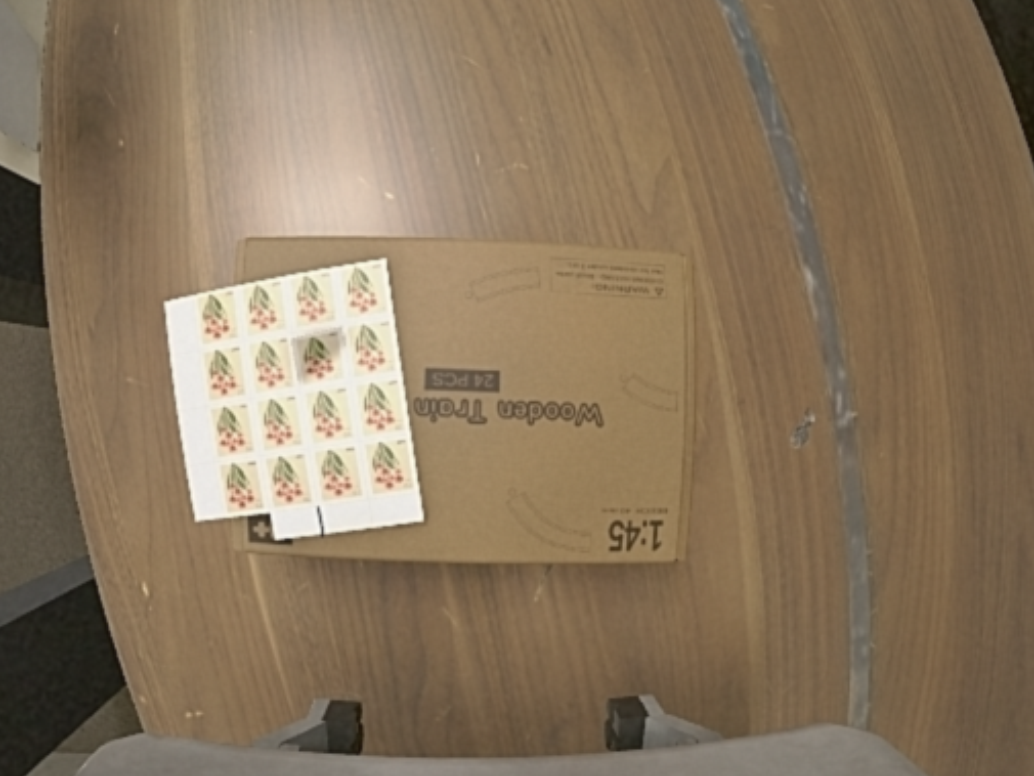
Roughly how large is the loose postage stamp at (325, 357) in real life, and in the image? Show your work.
Real span ≈ 2.2 cm
Edges: (294, 362), (345, 354)
Apparent span = √((345 - 294)² + (362 - 354)²) = 52 px
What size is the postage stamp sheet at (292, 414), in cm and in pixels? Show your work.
Real span ≈ 11.2 cm
Edges: (273, 278), (310, 536)
Apparent span = √((310 - 273)² + (536 - 278)²) = 261 px
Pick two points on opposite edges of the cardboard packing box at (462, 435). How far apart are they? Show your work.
Real span ≈ 14.0 cm
Edges: (460, 562), (467, 239)
Apparent span = √((467 - 460)² + (562 - 239)²) = 323 px
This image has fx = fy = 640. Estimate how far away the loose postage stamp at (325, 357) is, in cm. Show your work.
Depth = focal length × real span / apparent span = 640 × 2.2 / 52 = 27.1 cm
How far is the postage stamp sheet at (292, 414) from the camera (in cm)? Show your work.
Depth = focal length × real span / apparent span = 640 × 11.2 / 261 = 27.5 cm
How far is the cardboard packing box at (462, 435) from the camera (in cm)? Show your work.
Depth = focal length × real span / apparent span = 640 × 14.0 / 323 = 27.7 cm
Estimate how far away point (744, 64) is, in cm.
33.2
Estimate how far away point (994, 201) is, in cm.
33.6
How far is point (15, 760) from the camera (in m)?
0.431
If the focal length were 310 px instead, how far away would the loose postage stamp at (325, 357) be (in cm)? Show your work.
Depth = focal length × real span / apparent span = 310 × 2.2 / 52 = 13.1 cm
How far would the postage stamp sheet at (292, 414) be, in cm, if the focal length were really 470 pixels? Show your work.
Depth = focal length × real span / apparent span = 470 × 11.2 / 261 = 20.2 cm
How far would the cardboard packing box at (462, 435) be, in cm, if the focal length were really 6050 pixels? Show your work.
Depth = focal length × real span / apparent span = 6050 × 14.0 / 323 = 262.2 cm
